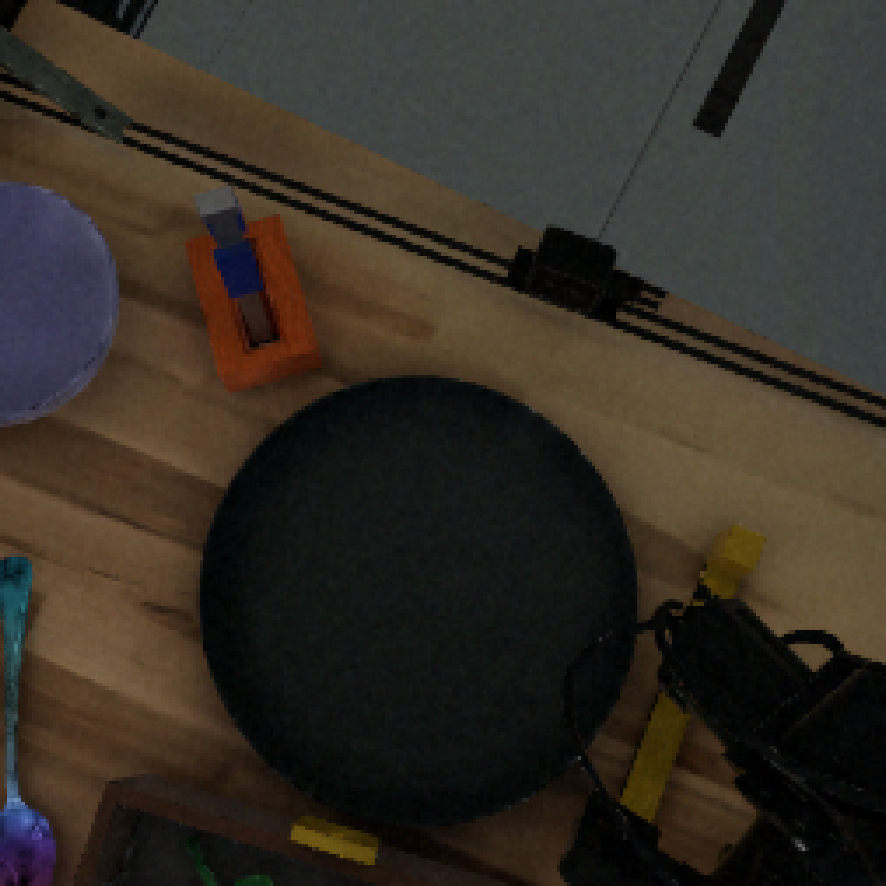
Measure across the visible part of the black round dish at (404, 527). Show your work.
Actual size ≈ 25.2 cm
Edge pixels: (322, 803), (501, 393)
Apparent size = √((501 − 322)² + (803 − 393)²) = 447 px
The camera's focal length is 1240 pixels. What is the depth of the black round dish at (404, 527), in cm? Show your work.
Depth = focal length × actual size ÷ apparent size = 1240 × 25.2 ÷ 447 = 69.9 cm
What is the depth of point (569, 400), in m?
0.77
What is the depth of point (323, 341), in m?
0.79
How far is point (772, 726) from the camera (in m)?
0.55
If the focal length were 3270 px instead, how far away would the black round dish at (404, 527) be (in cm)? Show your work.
Depth = focal length × actual size ÷ apparent size = 3270 × 25.2 ÷ 447 = 184.3 cm
